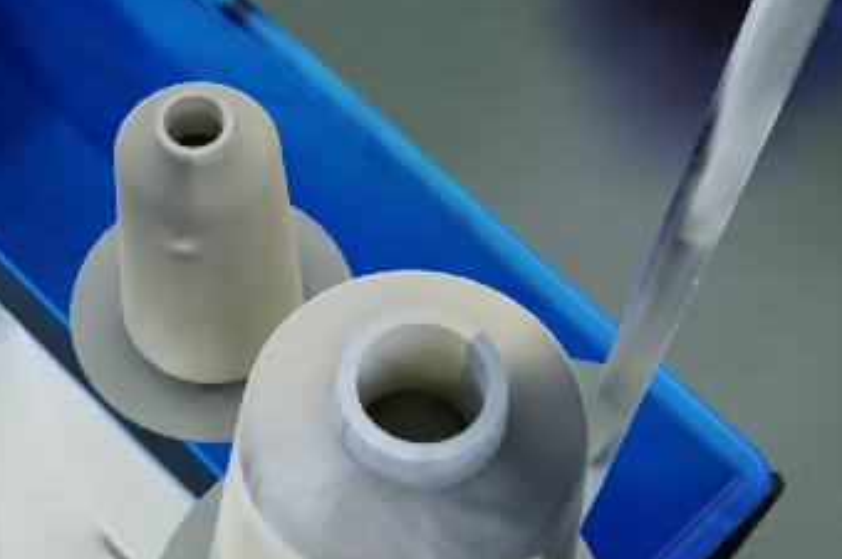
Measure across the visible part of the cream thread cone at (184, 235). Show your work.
Physical size ≈ 6.2 cm
Edge pixels: (118, 245), (291, 220)
Apparent size = √((291 − 118)² + (245 − 220)²) = 175 px
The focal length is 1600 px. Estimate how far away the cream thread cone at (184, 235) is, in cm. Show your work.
Distance from the camera = focal length × physical size ÷ apparent size = 1600 × 6.2 ÷ 175 = 56.7 cm
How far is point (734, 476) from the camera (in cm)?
96.8
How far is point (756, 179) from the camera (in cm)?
189.3
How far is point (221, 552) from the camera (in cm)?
47.0
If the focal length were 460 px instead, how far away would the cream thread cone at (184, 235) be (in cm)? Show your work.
Distance from the camera = focal length × physical size ÷ apparent size = 460 × 6.2 ÷ 175 = 16.3 cm
